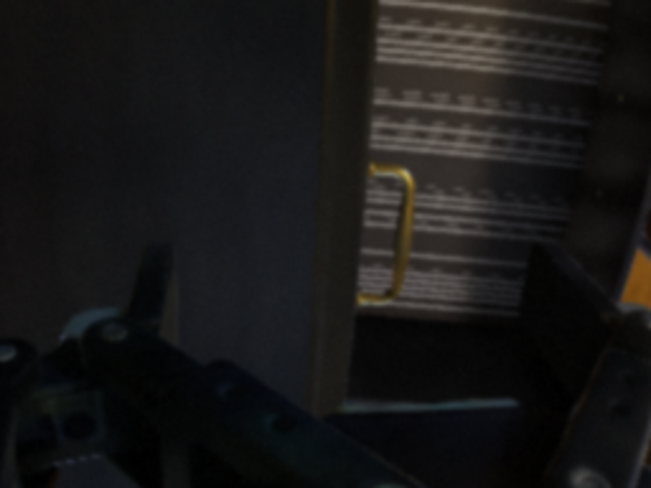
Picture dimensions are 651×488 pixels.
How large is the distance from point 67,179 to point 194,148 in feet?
0.198

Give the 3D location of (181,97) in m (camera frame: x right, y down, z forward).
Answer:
(-0.055, -0.058, 0.264)

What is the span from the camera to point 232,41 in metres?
0.252

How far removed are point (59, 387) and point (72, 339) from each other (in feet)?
0.049

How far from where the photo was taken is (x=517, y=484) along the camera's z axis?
0.285 ft

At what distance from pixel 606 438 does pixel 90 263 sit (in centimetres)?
26.6

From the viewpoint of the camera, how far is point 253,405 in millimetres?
89

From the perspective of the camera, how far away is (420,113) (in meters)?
0.686

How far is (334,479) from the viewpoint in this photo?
0.078 metres

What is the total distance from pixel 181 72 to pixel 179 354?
0.581 ft

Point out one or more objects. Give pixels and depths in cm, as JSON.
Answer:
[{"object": "drawer", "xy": [392, 293], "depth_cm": 45.9}]

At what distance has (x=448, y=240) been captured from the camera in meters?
0.759

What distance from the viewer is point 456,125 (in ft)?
2.267

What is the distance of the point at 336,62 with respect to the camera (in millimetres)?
258

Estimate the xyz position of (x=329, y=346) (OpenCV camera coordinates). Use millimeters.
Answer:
(2, 49, 329)
